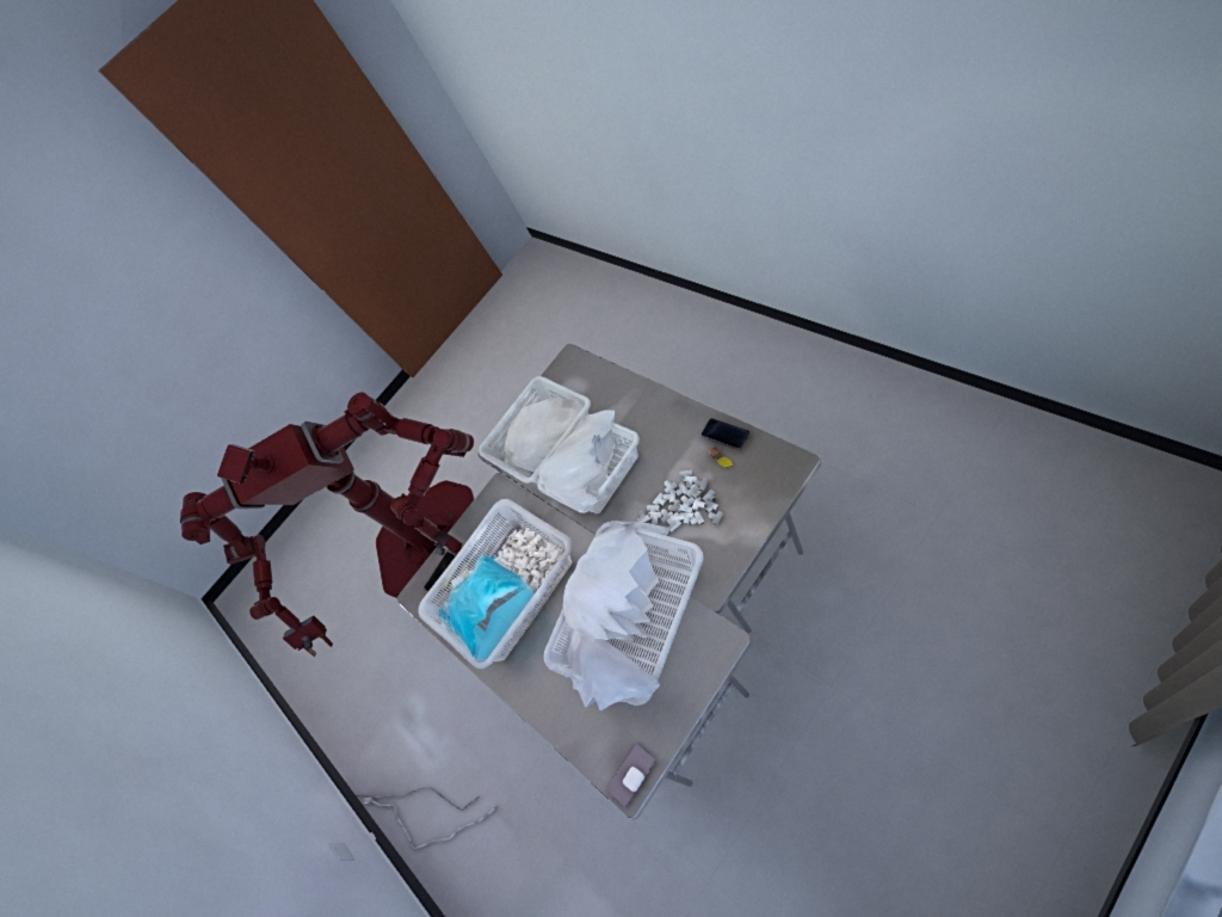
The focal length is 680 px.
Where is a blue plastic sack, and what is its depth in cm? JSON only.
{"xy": [466, 620], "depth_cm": 212.7}
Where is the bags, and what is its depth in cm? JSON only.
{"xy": [604, 605], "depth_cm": 199.1}
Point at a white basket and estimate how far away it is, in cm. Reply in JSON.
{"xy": [440, 628], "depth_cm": 222.5}
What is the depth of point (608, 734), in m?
1.996
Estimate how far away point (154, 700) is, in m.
2.606
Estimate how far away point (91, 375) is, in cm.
304.7
